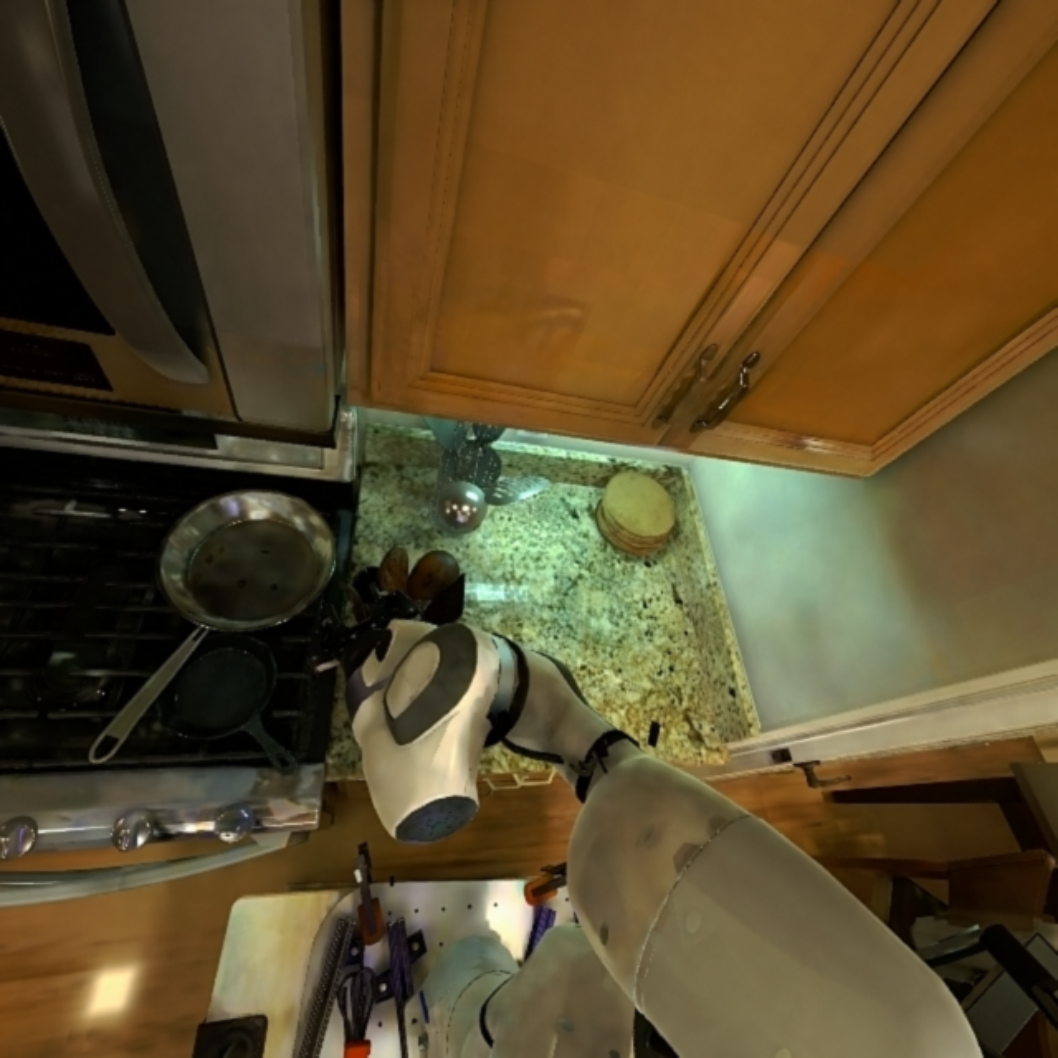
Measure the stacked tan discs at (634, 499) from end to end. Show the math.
Real span ≈ 17.6 cm
Edge pixels: (612, 477), (666, 532)
Span in the image = √((666 - 612)² + (532 - 477)²) = 77 px
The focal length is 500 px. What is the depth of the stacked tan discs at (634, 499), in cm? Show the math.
Distance = focal length × real span / span in the image = 500 × 17.6 / 77 = 114.3 cm
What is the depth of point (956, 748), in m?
1.263
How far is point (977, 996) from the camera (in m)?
0.484
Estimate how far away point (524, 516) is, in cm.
114.8
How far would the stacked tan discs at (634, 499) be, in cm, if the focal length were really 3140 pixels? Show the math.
Distance = focal length × real span / span in the image = 3140 × 17.6 / 77 = 717.7 cm
